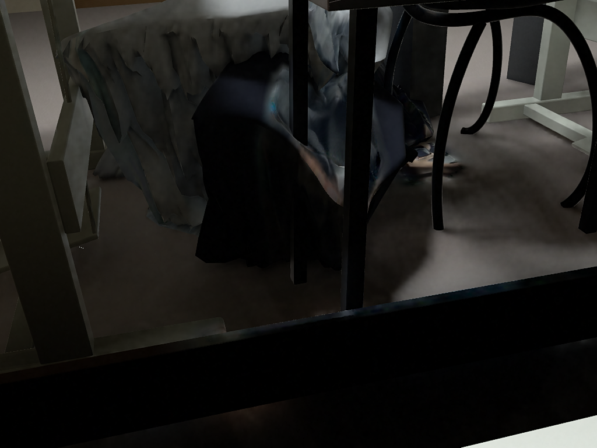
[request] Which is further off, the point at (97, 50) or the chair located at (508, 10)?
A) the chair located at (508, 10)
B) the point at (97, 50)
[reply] A
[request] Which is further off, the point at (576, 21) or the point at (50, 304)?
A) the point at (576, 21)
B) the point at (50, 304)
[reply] A
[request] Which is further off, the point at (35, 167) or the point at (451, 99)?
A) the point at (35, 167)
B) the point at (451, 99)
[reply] B
